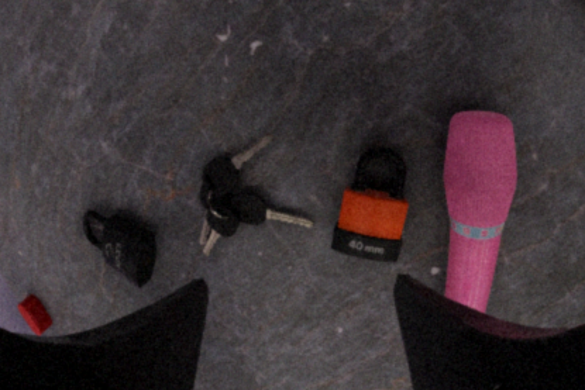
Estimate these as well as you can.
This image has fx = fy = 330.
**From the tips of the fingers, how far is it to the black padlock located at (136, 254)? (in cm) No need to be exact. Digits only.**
18

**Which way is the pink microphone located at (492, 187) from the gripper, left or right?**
right

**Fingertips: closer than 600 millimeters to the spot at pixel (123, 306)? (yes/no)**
Yes.

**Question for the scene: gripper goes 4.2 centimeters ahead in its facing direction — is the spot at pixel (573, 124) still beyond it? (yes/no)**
Yes.

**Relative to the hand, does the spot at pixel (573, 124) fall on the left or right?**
right

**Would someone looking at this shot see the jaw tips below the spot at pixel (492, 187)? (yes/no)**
Yes.

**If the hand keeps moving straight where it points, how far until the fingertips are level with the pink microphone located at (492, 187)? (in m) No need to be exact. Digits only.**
0.04

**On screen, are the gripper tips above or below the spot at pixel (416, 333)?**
Above.

